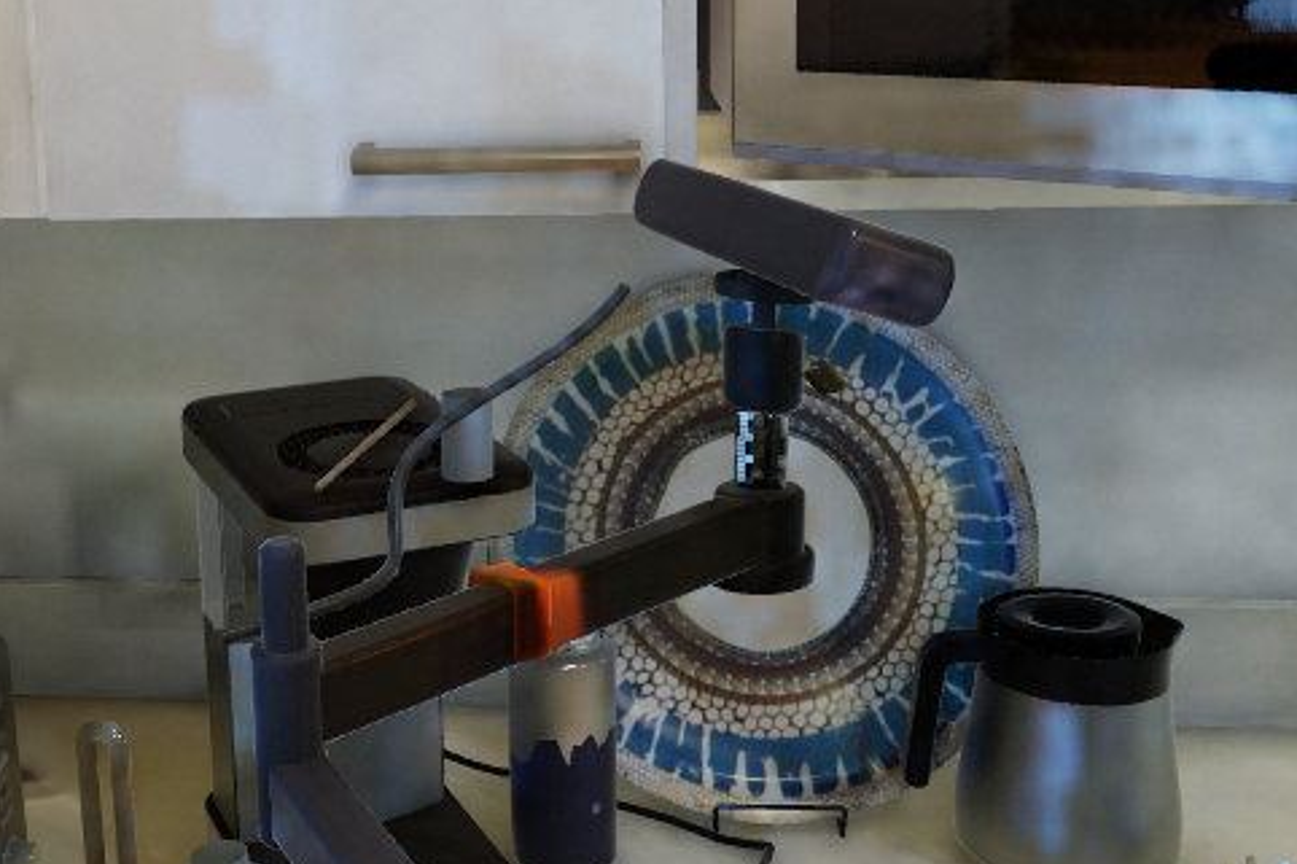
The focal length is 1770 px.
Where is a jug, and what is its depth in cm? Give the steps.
Pixel: (1048, 730)
Opposite edges: (904, 741), (1175, 741)
Span in the image = 1175 - 904 = 271 px
Physical span ≈ 17.9 cm
Depth = focal length × physical span / span in the image = 1770 × 17.9 / 271 = 116.9 cm
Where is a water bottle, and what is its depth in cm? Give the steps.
Pixel: (555, 717)
Opposite edges: (508, 754), (615, 754)
Span in the image = 615 - 508 = 107 px
Physical span ≈ 7.6 cm
Depth = focal length × physical span / span in the image = 1770 × 7.6 / 107 = 125.7 cm
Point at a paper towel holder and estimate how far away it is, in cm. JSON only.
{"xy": [122, 854], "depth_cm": 83.2}
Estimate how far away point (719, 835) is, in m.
1.296
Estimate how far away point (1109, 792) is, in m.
1.190
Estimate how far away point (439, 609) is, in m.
0.563
